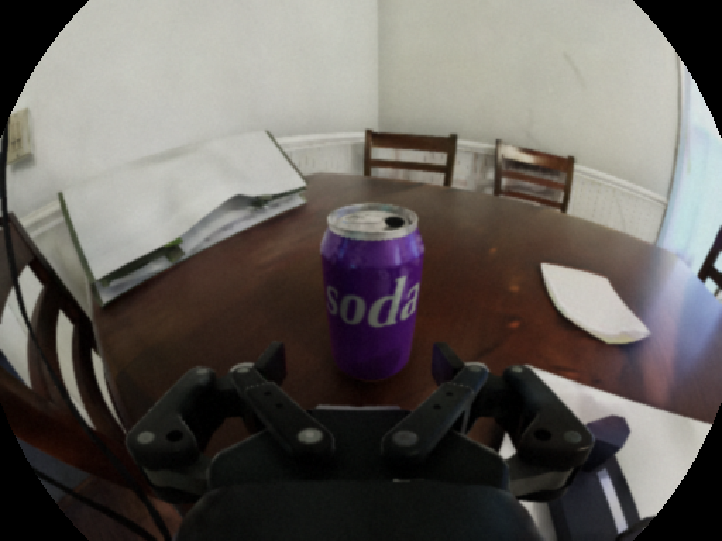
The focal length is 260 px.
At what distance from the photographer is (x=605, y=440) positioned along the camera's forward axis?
0.077m

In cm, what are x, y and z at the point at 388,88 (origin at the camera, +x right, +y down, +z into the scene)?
(16.5, -109.3, 131.7)

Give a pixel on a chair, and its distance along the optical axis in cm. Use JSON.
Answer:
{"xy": [530, 155], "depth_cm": 102.5}

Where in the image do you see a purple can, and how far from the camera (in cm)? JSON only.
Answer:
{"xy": [357, 262], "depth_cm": 13.8}

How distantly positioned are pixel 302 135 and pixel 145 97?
0.648 metres

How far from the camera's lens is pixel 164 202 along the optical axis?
0.375 m

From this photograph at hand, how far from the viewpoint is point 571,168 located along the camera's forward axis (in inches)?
36.23

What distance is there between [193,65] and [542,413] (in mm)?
971

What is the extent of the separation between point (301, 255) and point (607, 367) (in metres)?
0.426

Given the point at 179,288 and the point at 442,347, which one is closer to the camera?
the point at 442,347

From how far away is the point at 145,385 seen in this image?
17.1 centimetres

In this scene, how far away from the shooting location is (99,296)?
0.253 meters

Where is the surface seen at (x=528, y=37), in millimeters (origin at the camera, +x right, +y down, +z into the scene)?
(850, -1187, 771)

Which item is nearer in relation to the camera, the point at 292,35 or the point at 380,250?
the point at 380,250

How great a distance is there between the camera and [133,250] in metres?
0.298

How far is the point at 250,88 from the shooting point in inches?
27.92

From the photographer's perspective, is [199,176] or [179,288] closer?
[179,288]

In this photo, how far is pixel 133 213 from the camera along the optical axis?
333mm

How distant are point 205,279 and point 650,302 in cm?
72.3
